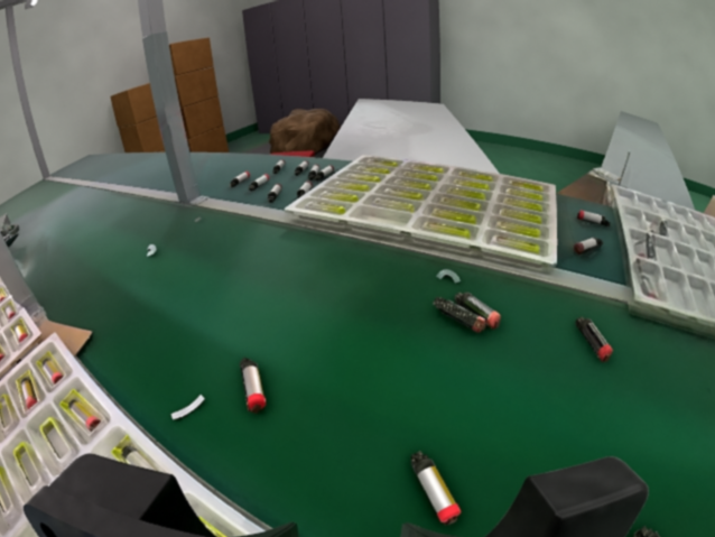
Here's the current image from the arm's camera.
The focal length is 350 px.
Can you tell me which is farther away, pixel (550,257) or the battery case at (87,415)? Reply in plain English.
Pixel (550,257), I'd say.
Which one is deeper in the image, the cases at (526,249) or the silver battery at (252,373)? Reply in plain English.
The cases is the farther one.
Say how much deeper pixel (460,175) sits than pixel (154,446). In centimetres, please. Reply in plain English.
Looks like 46.5 cm.
Pixel (253,536) is how far from the camera in centimetres? Reply in plain English.
The depth is 8.4 cm.
Identify the one closer to the camera: pixel (519,238) or pixel (93,392). Reply in plain English.
It's pixel (93,392).
Estimate the distance that separates the silver battery at (252,373) and the cases at (526,249). In centimetres, please. Reply in plain English.
Roughly 39.7 cm in a straight line.
Along the viewing direction, how far away is pixel (497,221) in centimetres? Reply in plain English.
I'd say 55.6 cm.
